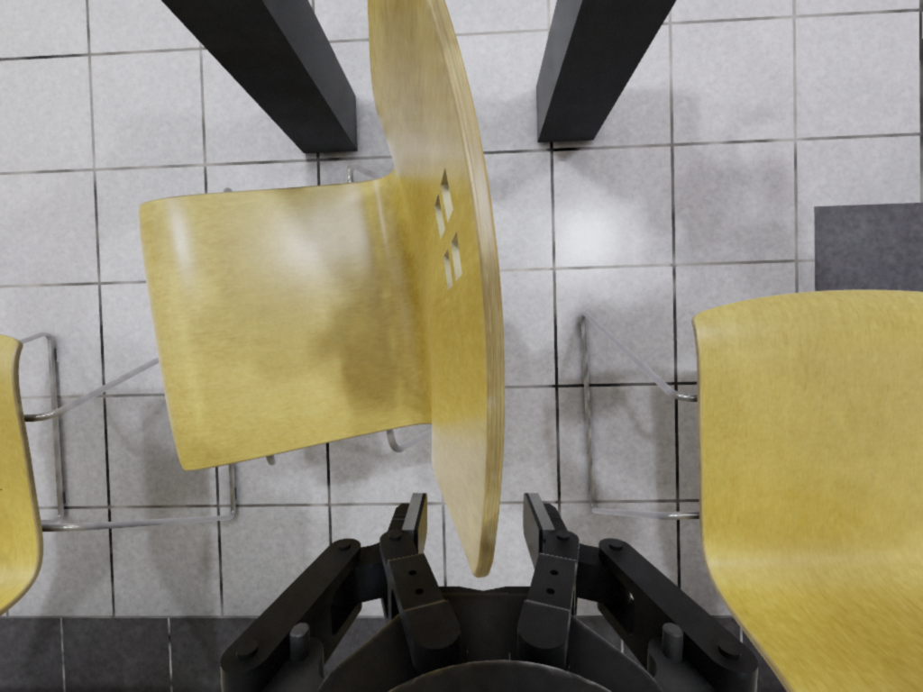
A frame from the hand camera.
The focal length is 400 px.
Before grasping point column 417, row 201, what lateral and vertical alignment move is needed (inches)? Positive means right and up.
(-1.8, +7.8)
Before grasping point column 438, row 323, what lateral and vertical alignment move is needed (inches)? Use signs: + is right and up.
(-1.1, +3.6)
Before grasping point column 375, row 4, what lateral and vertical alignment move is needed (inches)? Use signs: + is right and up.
(-2.8, +12.8)
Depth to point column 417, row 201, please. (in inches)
14.2
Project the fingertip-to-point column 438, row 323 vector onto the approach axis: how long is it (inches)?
6.7
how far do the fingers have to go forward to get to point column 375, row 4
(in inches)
5.0
